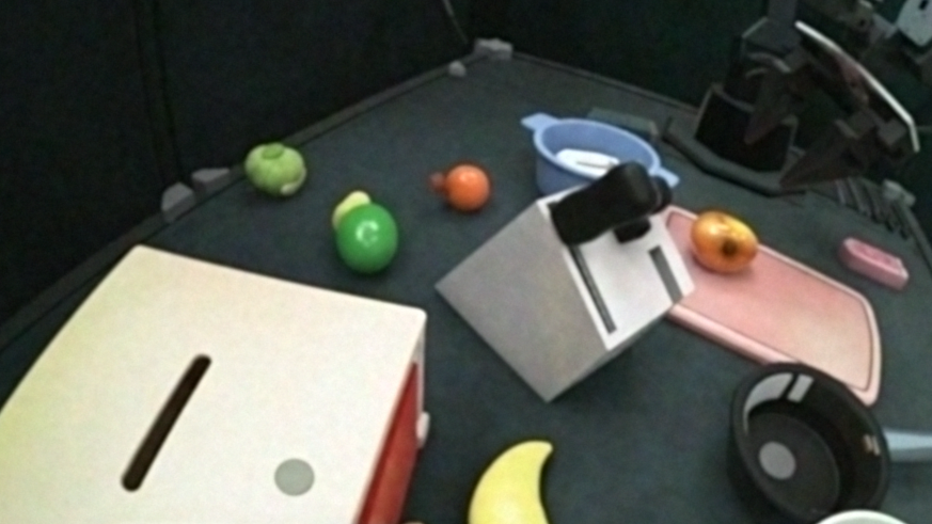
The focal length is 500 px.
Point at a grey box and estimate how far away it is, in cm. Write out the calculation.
Position in the image: (526, 282)
Opposite edges: (518, 216), (626, 346)
Size in the image = sqrt((626 - 518)^2 + (346 - 216)^2) = 169 px
Physical size: about 8.5 cm
Depth = focal length * physical size / size in the image = 500 * 8.5 / 169 = 25.1 cm
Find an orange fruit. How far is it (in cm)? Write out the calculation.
Position in the image: (471, 187)
Opposite edges: (454, 169), (466, 210)
Size in the image = sqrt((466 - 454)^2 + (210 - 169)^2) = 43 px
Physical size: about 3.3 cm
Depth = focal length * physical size / size in the image = 500 * 3.3 / 43 = 38.4 cm
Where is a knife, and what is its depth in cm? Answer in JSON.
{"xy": [614, 196], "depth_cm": 18.6}
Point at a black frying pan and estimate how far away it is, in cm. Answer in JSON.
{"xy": [800, 459], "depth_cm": 25.1}
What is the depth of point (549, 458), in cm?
24.0
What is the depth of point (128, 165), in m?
0.334
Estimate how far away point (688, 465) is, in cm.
24.6
